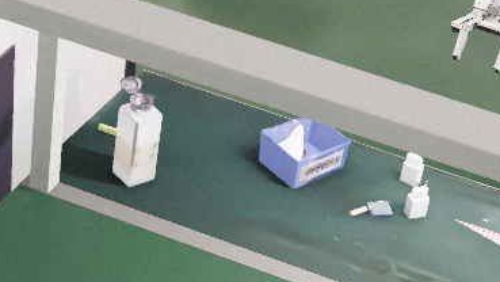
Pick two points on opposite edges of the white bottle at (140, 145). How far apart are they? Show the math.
Actual size ≈ 8.0 cm
Edges: (115, 143), (158, 148)
Apparent size = √((158 − 115)² + (148 − 143)²) = 43 px
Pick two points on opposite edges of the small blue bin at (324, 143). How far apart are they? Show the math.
Actual size ≈ 16.7 cm
Edges: (264, 164), (343, 136)
Apparent size = √((343 − 264)² + (164 − 136)²) = 84 px
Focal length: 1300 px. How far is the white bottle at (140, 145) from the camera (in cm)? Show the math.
Distance = focal length × actual size / apparent size = 1300 × 8.0 / 43 = 241.9 cm
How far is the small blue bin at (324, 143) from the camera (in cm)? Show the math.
Distance = focal length × actual size / apparent size = 1300 × 16.7 / 84 = 258.5 cm
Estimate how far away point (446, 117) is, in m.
1.240
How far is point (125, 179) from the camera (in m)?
2.441
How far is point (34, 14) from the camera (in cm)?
128.1
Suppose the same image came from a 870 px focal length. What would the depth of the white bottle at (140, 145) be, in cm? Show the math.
Distance = focal length × actual size / apparent size = 870 × 8.0 / 43 = 161.9 cm
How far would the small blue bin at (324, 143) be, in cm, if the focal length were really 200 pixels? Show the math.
Distance = focal length × actual size / apparent size = 200 × 16.7 / 84 = 39.8 cm
